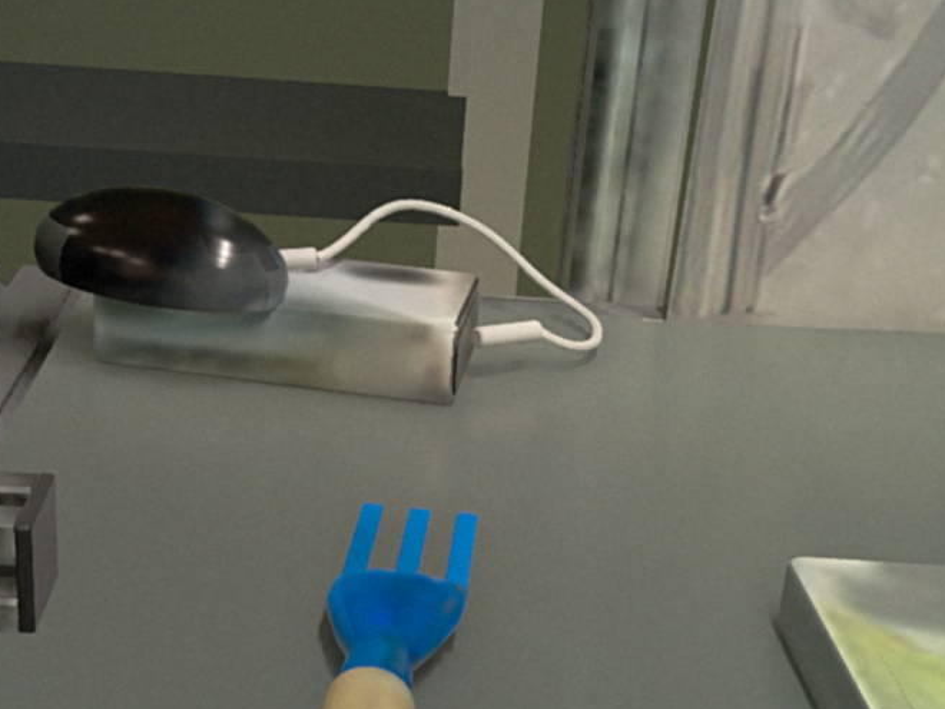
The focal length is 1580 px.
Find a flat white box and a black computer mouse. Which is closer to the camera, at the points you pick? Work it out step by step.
Flat white box: pixel (938, 666), depth ~ 34.3 cm
Black computer mouse: pixel (128, 227), depth ~ 49.1 cm
Comparison: 34.3 < 49.1
Answer: flat white box
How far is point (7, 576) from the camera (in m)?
0.367
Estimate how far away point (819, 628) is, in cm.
35.8
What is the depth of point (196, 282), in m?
0.487
